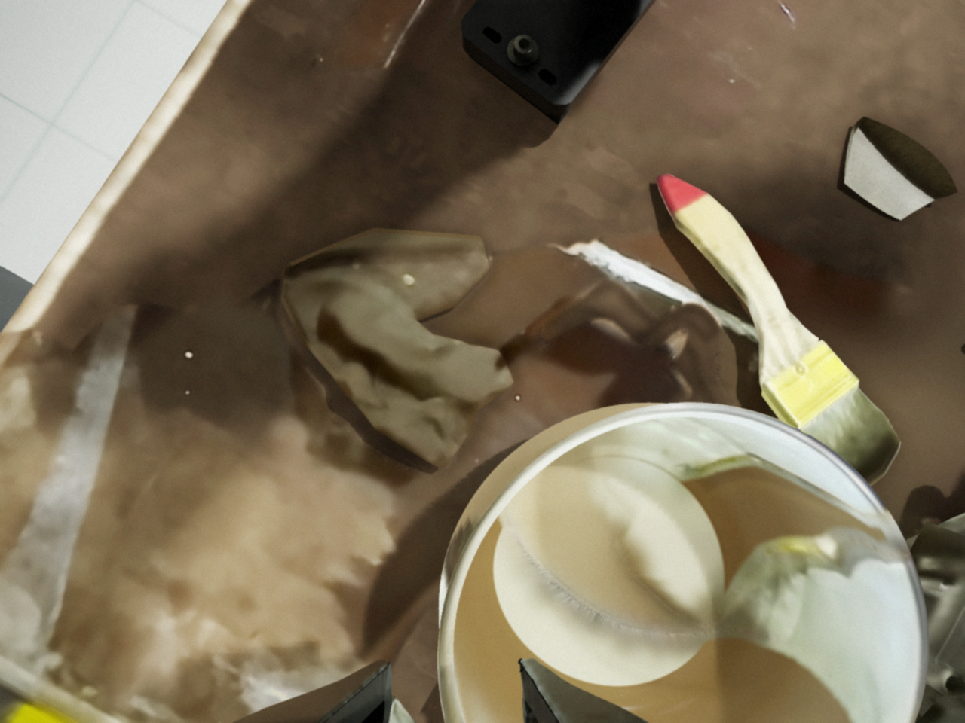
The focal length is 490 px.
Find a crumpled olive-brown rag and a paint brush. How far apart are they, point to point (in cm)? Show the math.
Crumpled olive-brown rag: pixel (393, 280), depth ≈ 25.1 cm
Paint brush: pixel (810, 385), depth ≈ 25.3 cm
Gap in the image plane ≈ 22.3 cm
Depth gap = 25.3 − 25.1 = 0.2 cm
Straight-line distance = √(gap in the image plane² + depth gap²) = √(22.3² + 0.2²) = 22.3 cm
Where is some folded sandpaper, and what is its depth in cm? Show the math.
Location: (886, 173)
Edges: (848, 142), (935, 200)
Span in the image = √((935 − 848)² + (200 − 142)²) = 105 px
Actual span ≈ 5.9 cm
Depth = focal length × actual span ÷ span in the image = 490 × 5.9 ÷ 105 = 27.5 cm
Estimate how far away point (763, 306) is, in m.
0.25
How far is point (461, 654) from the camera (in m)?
0.23
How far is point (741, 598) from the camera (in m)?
0.26
